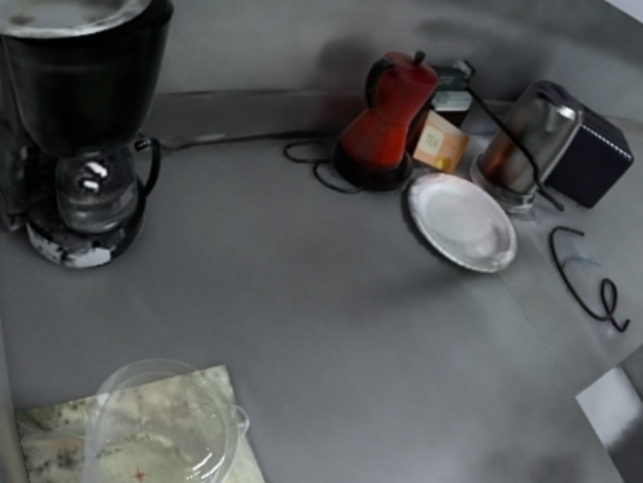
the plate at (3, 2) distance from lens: 34.9 centimeters
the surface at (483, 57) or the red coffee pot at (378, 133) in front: the red coffee pot at (378, 133)
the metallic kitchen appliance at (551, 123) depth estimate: 79.6 centimeters
